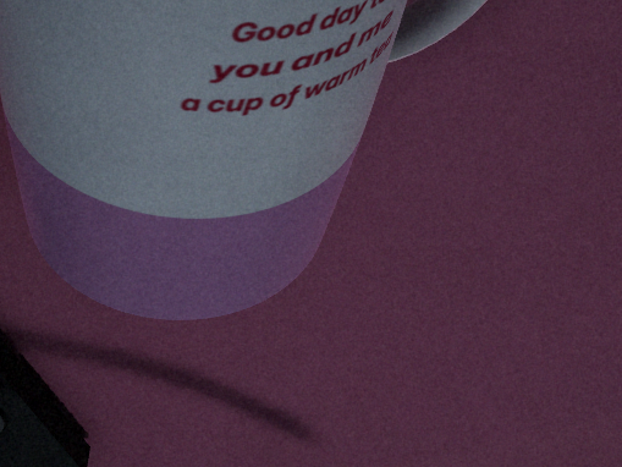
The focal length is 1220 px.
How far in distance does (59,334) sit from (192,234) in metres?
0.148

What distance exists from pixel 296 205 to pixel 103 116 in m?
0.045

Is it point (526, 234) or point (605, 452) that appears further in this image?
point (605, 452)

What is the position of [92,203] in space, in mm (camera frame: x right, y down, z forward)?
(-40, -6, 226)

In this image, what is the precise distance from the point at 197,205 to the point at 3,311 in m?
0.154

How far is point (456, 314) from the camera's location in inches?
14.11

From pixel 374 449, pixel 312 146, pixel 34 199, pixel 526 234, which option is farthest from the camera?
pixel 374 449

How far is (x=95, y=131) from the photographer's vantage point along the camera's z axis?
209 mm

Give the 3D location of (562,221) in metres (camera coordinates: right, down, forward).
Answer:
(0.069, -0.003, 0.332)

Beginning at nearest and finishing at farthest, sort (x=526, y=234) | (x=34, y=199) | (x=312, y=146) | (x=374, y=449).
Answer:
(x=312, y=146) < (x=34, y=199) < (x=526, y=234) < (x=374, y=449)

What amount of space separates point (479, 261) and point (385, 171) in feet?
0.145

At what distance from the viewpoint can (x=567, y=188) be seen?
32.3 cm

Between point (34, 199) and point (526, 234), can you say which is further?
point (526, 234)

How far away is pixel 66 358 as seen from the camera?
37.2cm

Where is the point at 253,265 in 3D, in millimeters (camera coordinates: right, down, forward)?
(-11, 6, 244)

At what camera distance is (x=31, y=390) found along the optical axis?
0.369 m

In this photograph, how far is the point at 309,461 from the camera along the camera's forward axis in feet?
1.341

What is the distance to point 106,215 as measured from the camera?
0.746 feet

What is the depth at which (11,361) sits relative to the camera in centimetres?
36.3

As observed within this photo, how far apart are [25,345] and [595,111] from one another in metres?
0.181

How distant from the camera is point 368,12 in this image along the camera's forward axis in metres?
0.200

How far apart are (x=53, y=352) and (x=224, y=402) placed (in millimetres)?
56
